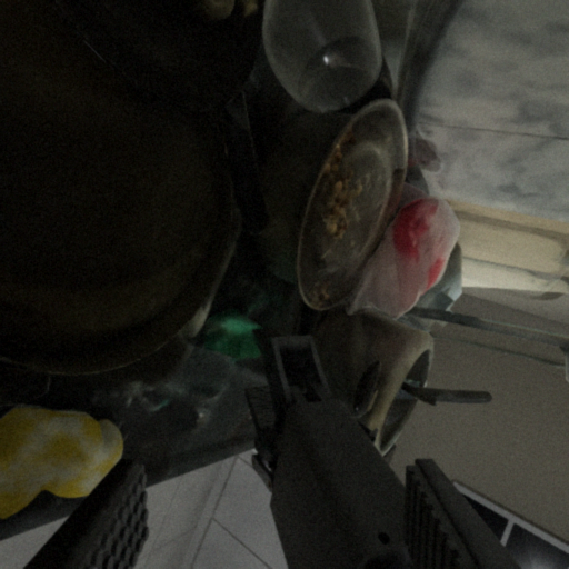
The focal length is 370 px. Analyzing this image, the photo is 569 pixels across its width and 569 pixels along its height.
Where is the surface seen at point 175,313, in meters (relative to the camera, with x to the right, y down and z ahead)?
(-0.084, 0.022, 0.285)

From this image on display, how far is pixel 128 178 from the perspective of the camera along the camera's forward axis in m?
0.229

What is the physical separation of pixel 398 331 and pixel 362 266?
10.9 cm

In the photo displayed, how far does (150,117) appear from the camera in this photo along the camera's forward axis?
0.748ft

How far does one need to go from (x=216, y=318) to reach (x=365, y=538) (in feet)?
0.819

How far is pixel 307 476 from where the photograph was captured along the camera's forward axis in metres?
0.200

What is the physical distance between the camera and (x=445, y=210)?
496 mm

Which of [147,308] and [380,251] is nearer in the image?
[147,308]

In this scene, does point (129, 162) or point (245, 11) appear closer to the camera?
point (129, 162)

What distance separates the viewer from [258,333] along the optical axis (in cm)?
32.8

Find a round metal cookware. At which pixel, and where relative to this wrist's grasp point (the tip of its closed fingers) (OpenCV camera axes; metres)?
(372,163), offset (0.094, -0.183, 0.278)

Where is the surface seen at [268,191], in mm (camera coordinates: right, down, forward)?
(-15, -87, 350)

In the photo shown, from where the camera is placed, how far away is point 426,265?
1.498ft

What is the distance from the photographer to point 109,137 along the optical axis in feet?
0.693

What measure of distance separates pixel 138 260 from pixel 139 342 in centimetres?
5.7

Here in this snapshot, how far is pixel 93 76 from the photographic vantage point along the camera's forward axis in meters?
0.194

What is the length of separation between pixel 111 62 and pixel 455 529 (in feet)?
0.674

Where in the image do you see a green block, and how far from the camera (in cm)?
(228, 340), 36.0 cm
